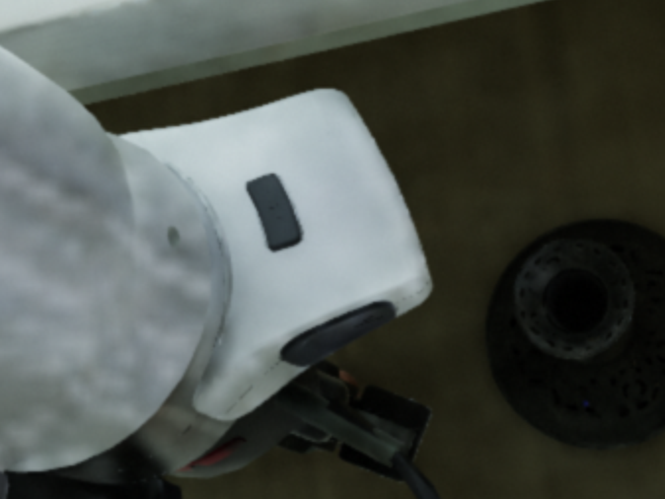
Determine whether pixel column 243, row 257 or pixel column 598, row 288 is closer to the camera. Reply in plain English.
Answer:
Looking at pixel column 243, row 257 and pixel column 598, row 288, the camera sits closer to pixel column 243, row 257.
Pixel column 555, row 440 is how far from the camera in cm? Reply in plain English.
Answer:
Pixel column 555, row 440 appears at a camera distance of 52.7 cm.
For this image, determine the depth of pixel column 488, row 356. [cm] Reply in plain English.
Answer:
The estimated depth of pixel column 488, row 356 from the camera is 54.0 cm.
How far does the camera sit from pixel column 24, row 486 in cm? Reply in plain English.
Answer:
The distance between the lens and pixel column 24, row 486 is 37.8 cm.
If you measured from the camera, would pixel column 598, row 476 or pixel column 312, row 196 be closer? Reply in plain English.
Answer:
Of pixel column 598, row 476 and pixel column 312, row 196, nearest the camera position is pixel column 312, row 196.
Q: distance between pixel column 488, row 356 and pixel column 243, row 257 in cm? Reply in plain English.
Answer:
Going straight from pixel column 488, row 356 to pixel column 243, row 257 covers 22.3 cm.
